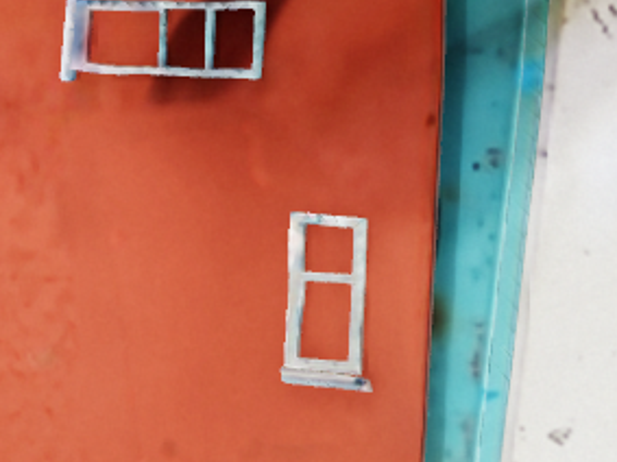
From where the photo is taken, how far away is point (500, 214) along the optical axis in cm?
30.8

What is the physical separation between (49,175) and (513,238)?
3.65 inches

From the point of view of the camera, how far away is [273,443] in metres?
0.316

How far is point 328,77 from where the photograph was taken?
308mm

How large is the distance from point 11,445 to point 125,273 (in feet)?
0.146

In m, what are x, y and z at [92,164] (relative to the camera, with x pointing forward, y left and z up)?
(0.321, 0.043, 0.013)

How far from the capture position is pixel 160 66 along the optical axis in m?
0.314

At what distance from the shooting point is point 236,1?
0.311 m

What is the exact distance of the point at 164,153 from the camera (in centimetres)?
31.7

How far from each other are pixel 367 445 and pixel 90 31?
0.319ft

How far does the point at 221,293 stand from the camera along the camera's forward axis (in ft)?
1.039

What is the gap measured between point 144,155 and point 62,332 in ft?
0.133

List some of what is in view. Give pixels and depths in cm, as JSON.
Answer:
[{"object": "red mat", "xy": [140, 221], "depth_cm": 32.0}]

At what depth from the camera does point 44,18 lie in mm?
321

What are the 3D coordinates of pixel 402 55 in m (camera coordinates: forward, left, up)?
(0.304, -0.017, 0.033)
